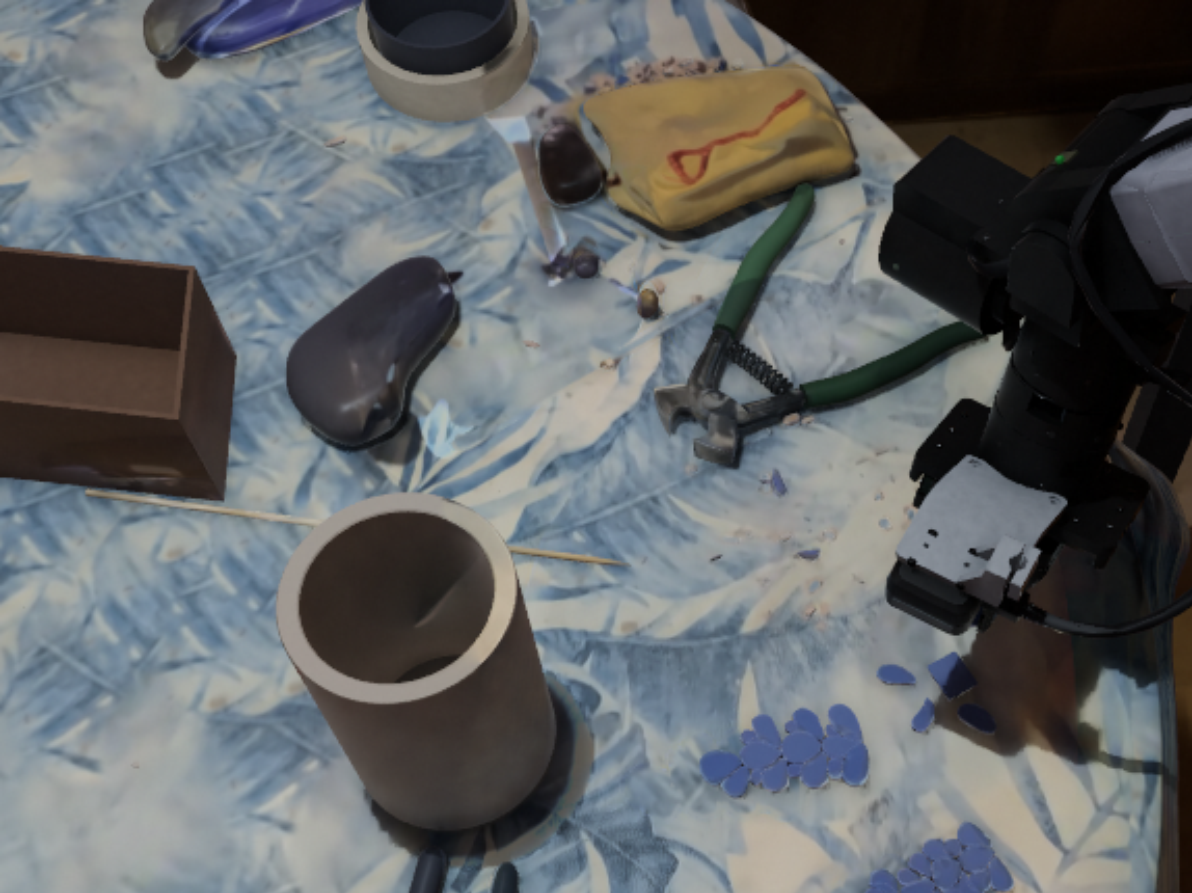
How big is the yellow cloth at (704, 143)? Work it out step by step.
Actual size ≈ 14.1 cm
Edge pixels: (608, 171), (834, 106)
Size in pixels = √((834 − 608)² + (171 − 106)²) = 235 px
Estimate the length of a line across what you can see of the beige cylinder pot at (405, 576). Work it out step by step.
Actual size ≈ 9.7 cm
Edge pixels: (313, 698), (531, 625)
Size in pixels = √((531 − 313)² + (698 − 625)²) = 230 px
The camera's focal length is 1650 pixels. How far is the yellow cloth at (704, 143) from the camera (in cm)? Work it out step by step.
Distance from the camera = focal length × actual size / size in pixels = 1650 × 14.1 / 235 = 99.0 cm
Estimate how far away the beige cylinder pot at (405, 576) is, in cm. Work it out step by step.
Distance from the camera = focal length × actual size / size in pixels = 1650 × 9.7 / 230 = 69.6 cm
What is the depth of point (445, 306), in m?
0.933
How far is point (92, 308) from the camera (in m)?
0.910
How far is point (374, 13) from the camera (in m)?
1.014
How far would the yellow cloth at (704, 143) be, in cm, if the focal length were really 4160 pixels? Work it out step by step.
Distance from the camera = focal length × actual size / size in pixels = 4160 × 14.1 / 235 = 249.6 cm
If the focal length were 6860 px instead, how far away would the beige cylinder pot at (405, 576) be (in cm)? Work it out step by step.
Distance from the camera = focal length × actual size / size in pixels = 6860 × 9.7 / 230 = 289.3 cm
